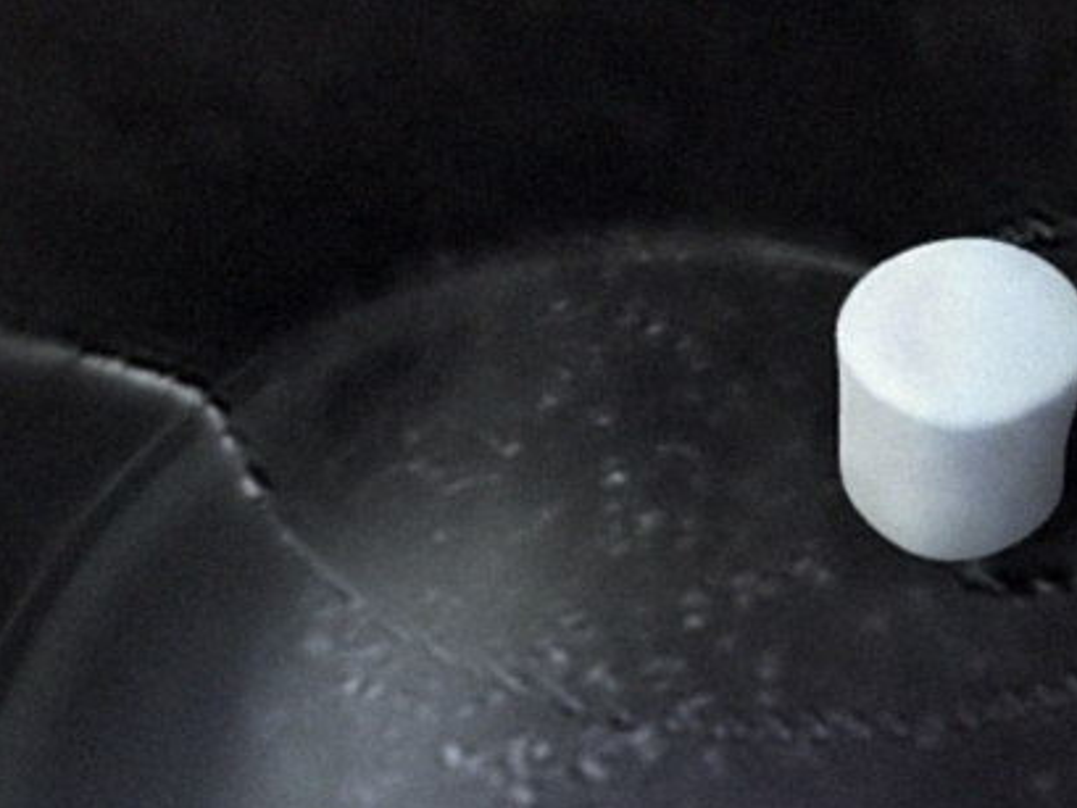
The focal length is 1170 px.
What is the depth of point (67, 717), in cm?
14.4
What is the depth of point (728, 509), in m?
0.149
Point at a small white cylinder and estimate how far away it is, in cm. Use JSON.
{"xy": [944, 448], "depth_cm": 12.1}
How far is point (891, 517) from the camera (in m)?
0.137
